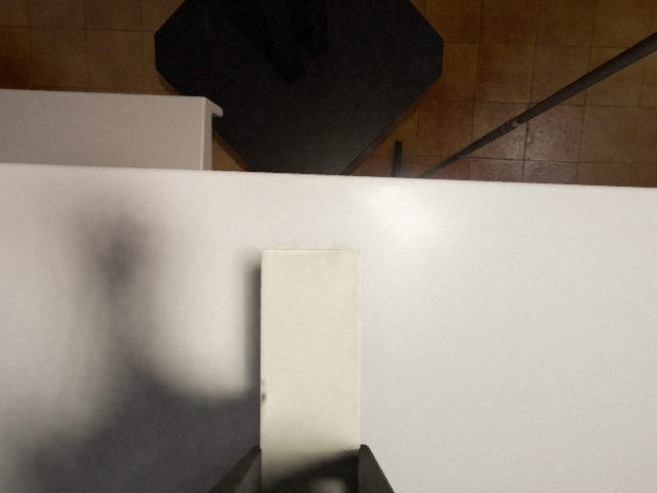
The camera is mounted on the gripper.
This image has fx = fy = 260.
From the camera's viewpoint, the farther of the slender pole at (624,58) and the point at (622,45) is the point at (622,45).
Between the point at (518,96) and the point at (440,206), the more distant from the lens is the point at (518,96).
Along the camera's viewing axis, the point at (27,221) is 142mm out.
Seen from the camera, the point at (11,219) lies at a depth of 142mm.
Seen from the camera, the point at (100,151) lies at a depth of 158mm.
